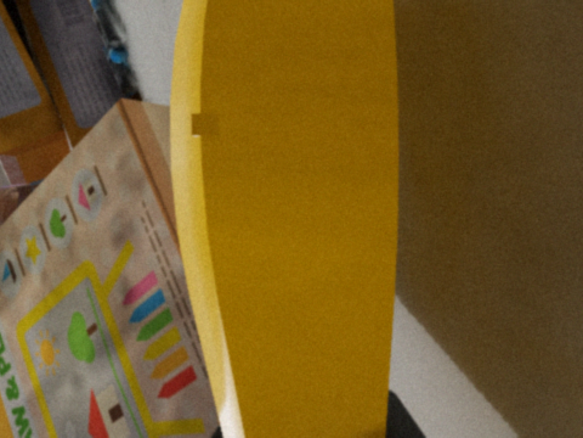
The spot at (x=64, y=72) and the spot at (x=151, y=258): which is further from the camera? The spot at (x=64, y=72)
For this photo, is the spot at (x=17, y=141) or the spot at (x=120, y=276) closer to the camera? The spot at (x=120, y=276)
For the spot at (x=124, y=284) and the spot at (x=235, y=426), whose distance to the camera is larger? The spot at (x=124, y=284)
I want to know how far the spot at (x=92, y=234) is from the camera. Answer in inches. ~14.3 in
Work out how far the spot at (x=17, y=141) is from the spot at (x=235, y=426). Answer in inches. ~22.3 in
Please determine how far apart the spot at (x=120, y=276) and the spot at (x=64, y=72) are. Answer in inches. ~12.3 in
